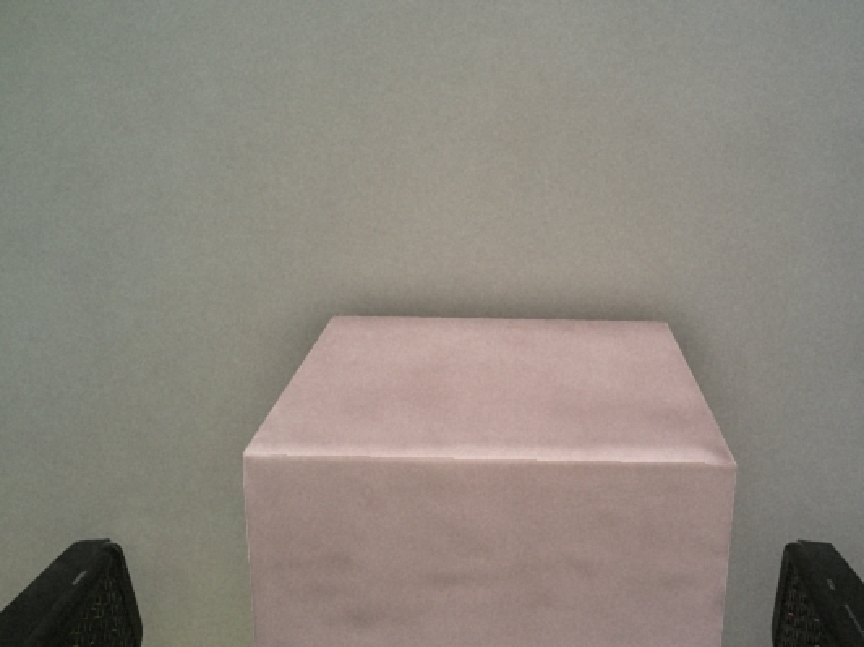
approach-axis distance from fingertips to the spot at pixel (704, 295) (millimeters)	45
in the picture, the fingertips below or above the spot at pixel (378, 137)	below
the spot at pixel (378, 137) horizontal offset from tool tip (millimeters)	left 14
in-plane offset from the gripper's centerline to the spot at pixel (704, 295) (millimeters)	right 42, up 26
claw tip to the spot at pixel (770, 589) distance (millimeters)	73
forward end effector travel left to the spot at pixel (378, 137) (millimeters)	52
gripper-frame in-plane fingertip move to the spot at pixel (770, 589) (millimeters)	right 58, down 31
